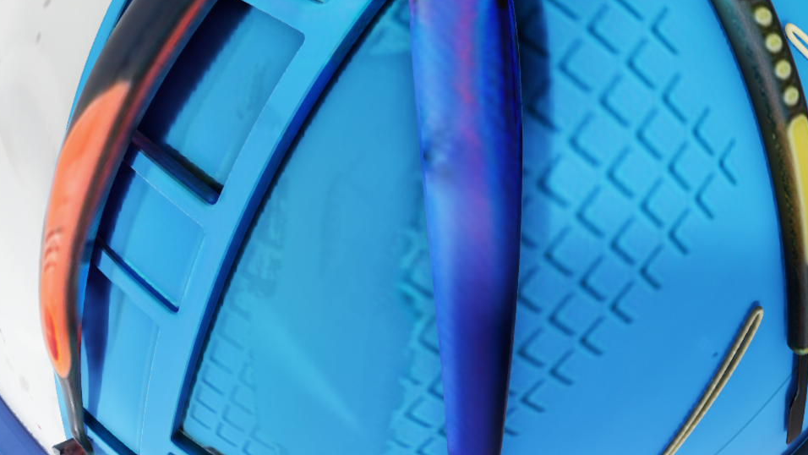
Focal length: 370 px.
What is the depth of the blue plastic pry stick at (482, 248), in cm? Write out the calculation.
Actual span ~ 1.1 cm
Endpoints: (429, 252), (520, 246)
Span in pixels = sqrt((520 - 429)**2 + (252 - 246)**2) = 91 px
Depth = focal length * actual span / span in pixels = 370 * 1.1 / 91 = 4.5 cm
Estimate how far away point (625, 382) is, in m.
0.064
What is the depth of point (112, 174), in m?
0.043
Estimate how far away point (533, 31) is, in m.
0.045
